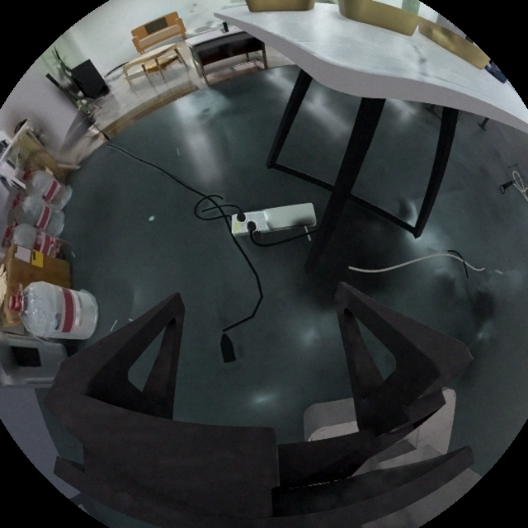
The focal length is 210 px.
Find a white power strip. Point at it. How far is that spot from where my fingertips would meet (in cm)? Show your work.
Where the fingertips would meet: at (258, 296), depth ≈ 11.5 cm
White power strip: at (263, 216), depth ≈ 83.7 cm
Ahead = object depth - fingertip depth = 83.7 - 11.5 = 72.2 cm
Right of the fingertips ≈ 0.1 cm
Down from the fingertips ≈ -21.0 cm
Distance = sqrt(ahead^2 + right^2 + down^2) = sqrt(72.2^2 + 0.1^2 + (-21.0)^2) = 75.2 cm
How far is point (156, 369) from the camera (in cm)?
8.9
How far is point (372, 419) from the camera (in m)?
0.065
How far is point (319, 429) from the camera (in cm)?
42.0
